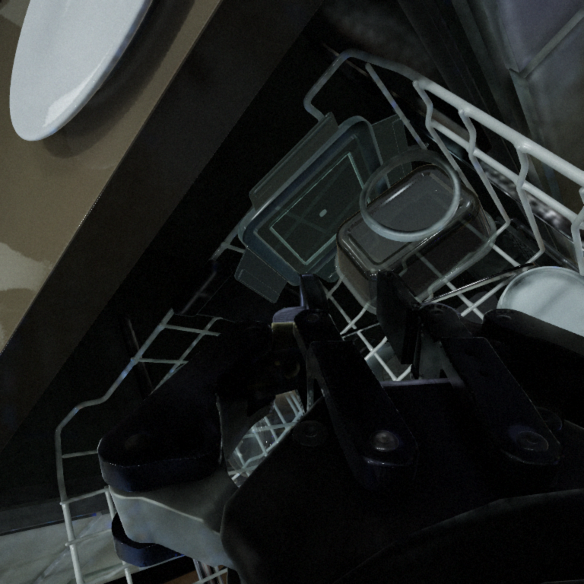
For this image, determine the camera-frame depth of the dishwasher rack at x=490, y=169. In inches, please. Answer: 14.2 inches
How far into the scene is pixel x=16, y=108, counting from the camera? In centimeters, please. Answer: 26.0 centimeters
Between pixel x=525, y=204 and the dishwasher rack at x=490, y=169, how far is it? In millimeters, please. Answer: 100 millimeters
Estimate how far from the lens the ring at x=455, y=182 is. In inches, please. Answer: 13.8 inches
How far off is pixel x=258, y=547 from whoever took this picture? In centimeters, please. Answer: 6.3 centimeters
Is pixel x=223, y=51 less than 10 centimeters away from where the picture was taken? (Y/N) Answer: N
